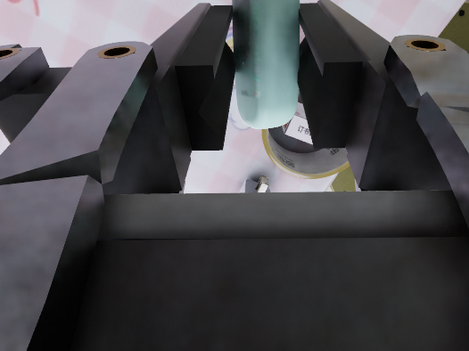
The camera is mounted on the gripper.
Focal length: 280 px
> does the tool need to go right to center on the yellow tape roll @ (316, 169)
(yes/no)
Yes.
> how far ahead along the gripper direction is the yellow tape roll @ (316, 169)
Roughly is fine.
Roughly 6cm.
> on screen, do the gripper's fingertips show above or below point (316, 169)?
Above.
